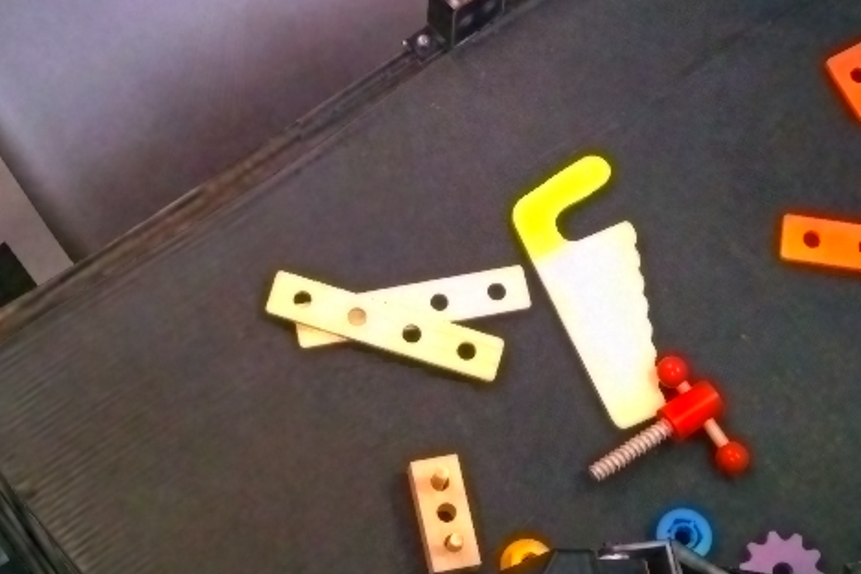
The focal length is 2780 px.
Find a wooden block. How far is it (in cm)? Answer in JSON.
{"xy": [451, 560], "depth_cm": 169.7}
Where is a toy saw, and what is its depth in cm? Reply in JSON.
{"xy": [624, 363], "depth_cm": 175.8}
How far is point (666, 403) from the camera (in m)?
1.740
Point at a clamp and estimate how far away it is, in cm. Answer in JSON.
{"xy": [692, 403], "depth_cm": 173.3}
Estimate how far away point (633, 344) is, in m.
1.762
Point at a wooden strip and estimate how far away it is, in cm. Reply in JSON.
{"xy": [444, 341], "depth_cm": 175.3}
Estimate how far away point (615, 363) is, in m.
1.758
